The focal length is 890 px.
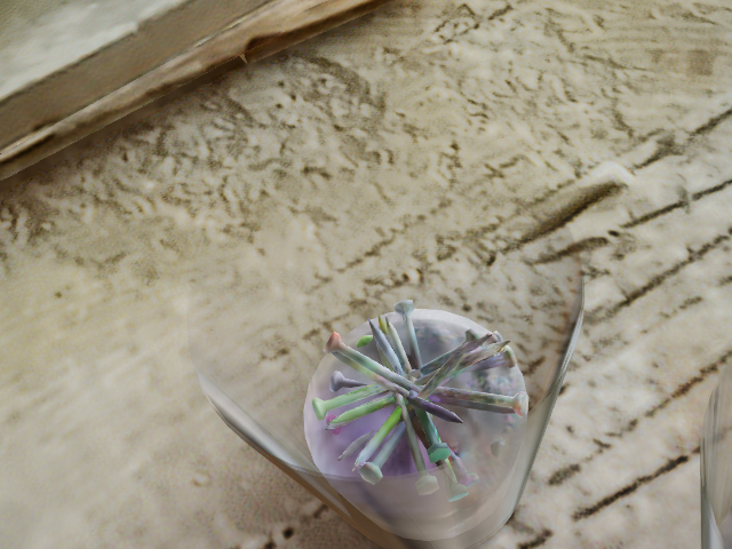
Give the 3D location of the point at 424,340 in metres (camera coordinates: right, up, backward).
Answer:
(0.013, -0.014, -0.194)

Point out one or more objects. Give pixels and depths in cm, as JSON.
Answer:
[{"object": "clear cup", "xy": [381, 337], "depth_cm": 19.1}]

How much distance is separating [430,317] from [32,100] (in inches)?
5.57

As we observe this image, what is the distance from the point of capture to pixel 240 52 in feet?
0.961

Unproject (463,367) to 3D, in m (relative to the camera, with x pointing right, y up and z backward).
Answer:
(0.020, -0.019, -0.185)

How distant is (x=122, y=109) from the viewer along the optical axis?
0.936 ft

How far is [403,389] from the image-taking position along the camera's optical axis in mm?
185

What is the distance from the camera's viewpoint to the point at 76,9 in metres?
0.270

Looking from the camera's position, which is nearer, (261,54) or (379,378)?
(379,378)

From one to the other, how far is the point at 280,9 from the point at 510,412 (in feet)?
0.554

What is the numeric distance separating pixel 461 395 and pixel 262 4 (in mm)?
159

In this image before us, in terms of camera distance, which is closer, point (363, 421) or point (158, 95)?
point (363, 421)

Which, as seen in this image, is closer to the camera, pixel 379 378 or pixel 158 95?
pixel 379 378

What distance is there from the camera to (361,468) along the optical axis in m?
0.171

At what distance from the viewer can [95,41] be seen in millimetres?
260

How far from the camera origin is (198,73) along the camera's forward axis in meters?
0.291

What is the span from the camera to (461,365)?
18.5 cm

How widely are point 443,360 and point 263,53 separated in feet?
0.512
